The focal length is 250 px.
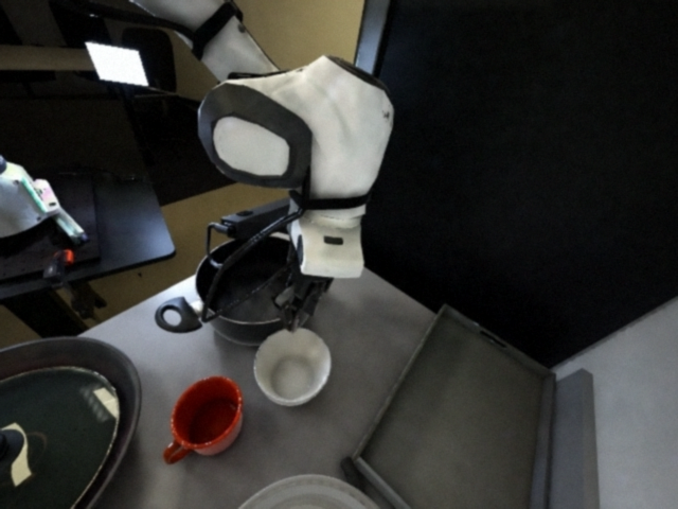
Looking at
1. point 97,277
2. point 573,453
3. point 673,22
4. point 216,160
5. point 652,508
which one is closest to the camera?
point 216,160

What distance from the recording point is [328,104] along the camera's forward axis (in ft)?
0.695

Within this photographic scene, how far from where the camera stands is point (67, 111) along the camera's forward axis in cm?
106.3

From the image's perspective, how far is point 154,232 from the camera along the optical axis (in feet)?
2.119

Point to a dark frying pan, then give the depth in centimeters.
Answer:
(47,349), 42.0 centimeters

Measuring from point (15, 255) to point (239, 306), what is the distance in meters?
0.456

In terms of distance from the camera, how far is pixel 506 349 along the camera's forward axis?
601 millimetres

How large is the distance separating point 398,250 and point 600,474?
1.757 ft

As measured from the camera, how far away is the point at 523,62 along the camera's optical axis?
0.412 m

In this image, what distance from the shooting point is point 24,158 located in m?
0.783

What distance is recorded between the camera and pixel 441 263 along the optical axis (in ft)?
2.203

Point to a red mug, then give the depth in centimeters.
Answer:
(214, 429), 40.9 centimeters

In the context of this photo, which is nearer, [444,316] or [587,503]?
[587,503]

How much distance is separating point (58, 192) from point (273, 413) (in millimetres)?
806

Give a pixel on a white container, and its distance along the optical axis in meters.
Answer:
(296, 364), 0.506 meters

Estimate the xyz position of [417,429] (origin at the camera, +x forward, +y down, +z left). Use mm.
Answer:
(459, 316, -142)

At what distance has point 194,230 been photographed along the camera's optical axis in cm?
205.7

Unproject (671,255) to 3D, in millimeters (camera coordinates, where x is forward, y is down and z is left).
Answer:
(408, 1, -531)

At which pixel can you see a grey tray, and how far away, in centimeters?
(479, 437), 46.7 centimeters

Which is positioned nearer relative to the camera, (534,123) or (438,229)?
(534,123)

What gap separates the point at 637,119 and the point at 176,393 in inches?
32.94
